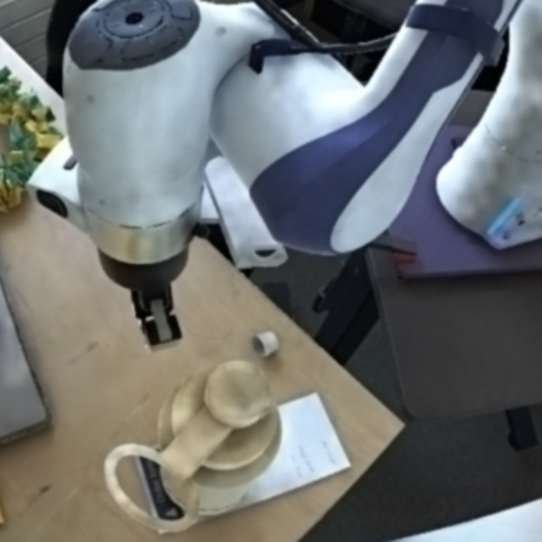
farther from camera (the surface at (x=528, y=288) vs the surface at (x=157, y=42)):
the surface at (x=528, y=288)
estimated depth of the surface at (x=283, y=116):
29.5 cm
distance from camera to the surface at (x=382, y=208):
30.3 cm
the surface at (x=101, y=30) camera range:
25.9 cm
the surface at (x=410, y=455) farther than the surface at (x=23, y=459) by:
83.8 cm
